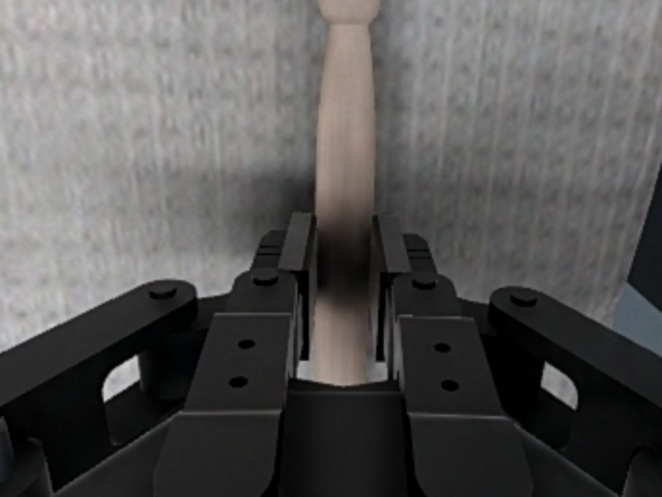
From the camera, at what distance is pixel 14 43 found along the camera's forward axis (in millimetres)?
151

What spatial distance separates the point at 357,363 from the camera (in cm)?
16.6

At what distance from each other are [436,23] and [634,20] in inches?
2.15

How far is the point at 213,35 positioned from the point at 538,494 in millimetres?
130

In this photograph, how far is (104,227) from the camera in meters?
0.174

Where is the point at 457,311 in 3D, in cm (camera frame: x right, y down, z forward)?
(2.3, 1.1, 10.8)

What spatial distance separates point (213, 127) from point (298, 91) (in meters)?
0.025

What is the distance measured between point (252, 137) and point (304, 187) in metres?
0.020

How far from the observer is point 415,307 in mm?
109

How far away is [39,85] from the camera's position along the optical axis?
156 millimetres

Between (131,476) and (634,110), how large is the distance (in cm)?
16.1

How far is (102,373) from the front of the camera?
0.320ft

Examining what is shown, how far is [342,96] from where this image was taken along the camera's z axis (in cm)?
13.7

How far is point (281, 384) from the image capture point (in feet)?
0.263

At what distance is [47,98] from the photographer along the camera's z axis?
0.157m

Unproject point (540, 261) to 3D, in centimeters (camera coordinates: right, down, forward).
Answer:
(6.6, 0.4, 18.8)

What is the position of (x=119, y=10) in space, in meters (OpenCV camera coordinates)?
(-0.052, -0.059, 0.151)
